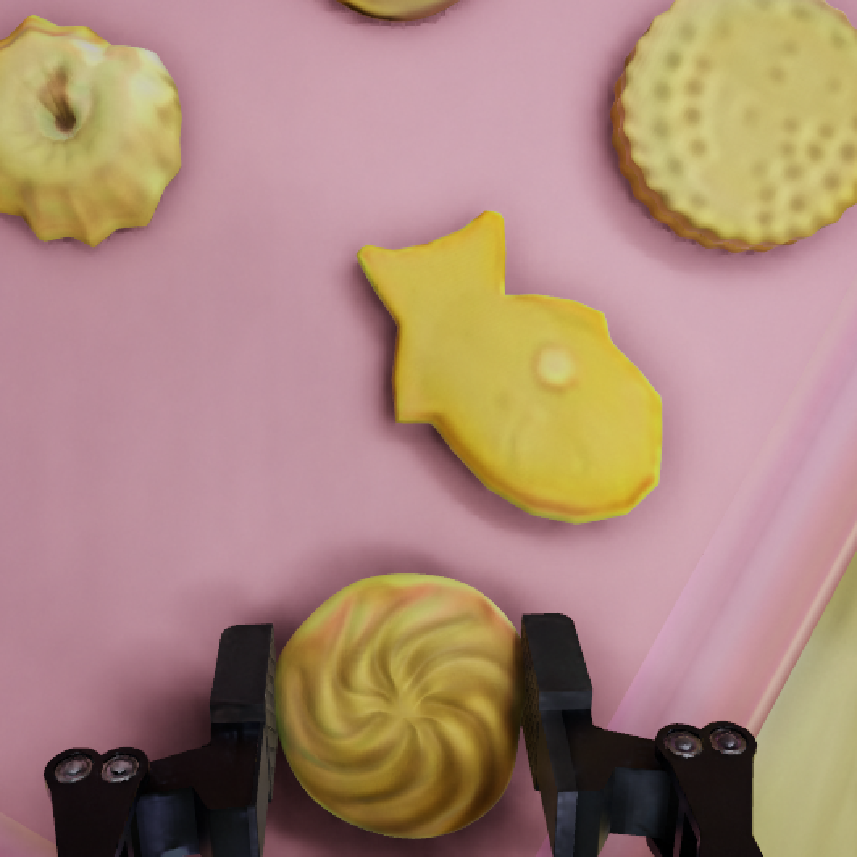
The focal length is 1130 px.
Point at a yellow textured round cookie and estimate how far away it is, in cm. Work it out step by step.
Position in the image: (769, 146)
Opposite edges: (671, 228), (830, 6)
Size in the image = sqrt((830 - 671)^2 + (228 - 6)^2) = 273 px
Real size: about 4.8 cm
Distance = focal length * real size / size in the image = 1130 * 4.8 / 273 = 19.9 cm
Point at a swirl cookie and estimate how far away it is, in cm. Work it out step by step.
Position in the image: (428, 664)
Opposite edges: (399, 572), (399, 837)
Size in the image = 837 - 572 = 265 px
Real size: about 3.9 cm
Distance = focal length * real size / size in the image = 1130 * 3.9 / 265 = 16.6 cm
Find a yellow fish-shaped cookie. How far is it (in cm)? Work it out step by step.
Position in the image: (528, 360)
Opposite edges: (372, 245), (639, 503)
Size in the image = sqrt((639 - 372)^2 + (503 - 245)^2) = 371 px
Real size: about 6.3 cm
Distance = focal length * real size / size in the image = 1130 * 6.3 / 371 = 19.2 cm
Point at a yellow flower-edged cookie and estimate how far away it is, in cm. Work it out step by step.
Position in the image: (45, 126)
Opposite edges: (32, 230), (105, 40)
Size in the image = sqrt((105 - 32)^2 + (230 - 40)^2) = 204 px
Real size: about 3.6 cm
Distance = focal length * real size / size in the image = 1130 * 3.6 / 204 = 19.9 cm
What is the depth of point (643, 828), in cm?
15.4
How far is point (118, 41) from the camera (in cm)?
20.6
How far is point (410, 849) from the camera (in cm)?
19.6
